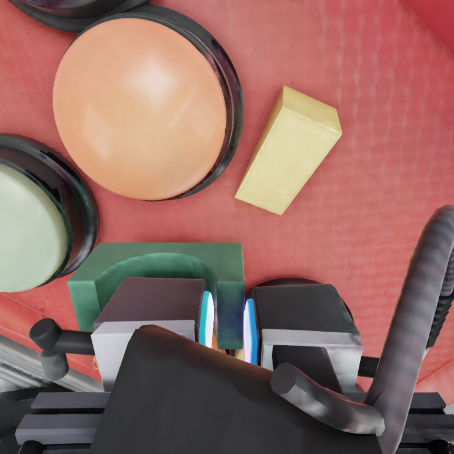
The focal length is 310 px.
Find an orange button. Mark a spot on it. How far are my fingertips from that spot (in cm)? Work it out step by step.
Where the fingertips would meet: pixel (228, 295), depth ~ 11.5 cm
Orange button: pixel (130, 78), depth ~ 11.6 cm
Forward = object depth - fingertip depth = 11.6 - 11.5 = 0.1 cm
Right of the fingertips ~ -3.6 cm
Down from the fingertips ~ -8.0 cm
Distance = sqrt(forward**2 + right**2 + down**2) = sqrt(0.1**2 + (-3.6)**2 + (-8.0)**2) = 8.8 cm
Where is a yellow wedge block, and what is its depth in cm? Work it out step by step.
Pixel: (281, 155)
Edges: (268, 210), (316, 99)
Span in pixels = sqrt((316 - 268)**2 + (210 - 99)**2) = 121 px
True span ~ 6.2 cm
Distance = focal length * true span / span in pixels = 310 * 6.2 / 121 = 15.9 cm
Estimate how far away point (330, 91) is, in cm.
15.3
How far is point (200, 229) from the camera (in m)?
0.186
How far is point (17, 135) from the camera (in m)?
0.158
